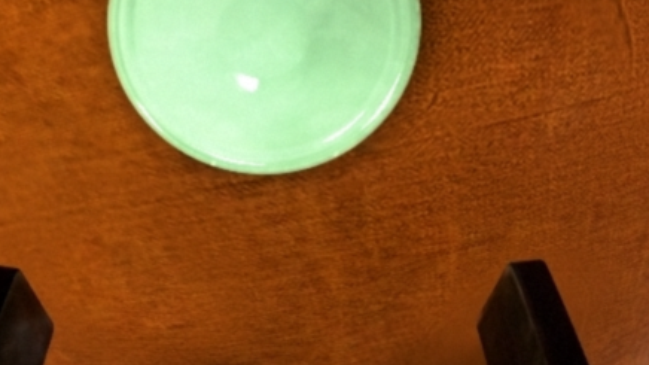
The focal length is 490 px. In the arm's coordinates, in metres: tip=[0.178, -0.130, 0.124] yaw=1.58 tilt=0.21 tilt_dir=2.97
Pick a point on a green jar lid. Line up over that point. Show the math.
Green jar lid: pixel (274, 37)
Spot straight below the gripper: (259, 140)
Gap right in the picture ≈ 0.004 m
Gap up in the picture ≈ 0.029 m
Picture right, in the arm's axes = (cos(yaw), sin(yaw)) = (cos(1.58), sin(1.58)) = (-0.009, 1.000)
Picture up, in the arm's axes = (-sin(yaw), cos(yaw)) = (-1.000, -0.009)
Move = gap right * picture right + gap up * picture up = 0.004 * (-0.009, 1.000) + 0.029 * (-1.000, -0.009) = (-0.029, 0.004) m
New position = tip + move = (0.178, -0.130) + (-0.029, 0.004) = (0.149, -0.126) m
Distance to move = sqrt((-0.029)^2 + 0.004^2) = 0.029 m
Lined up before the move (within 0.02 m)? 0.029 >= 0.02, so no
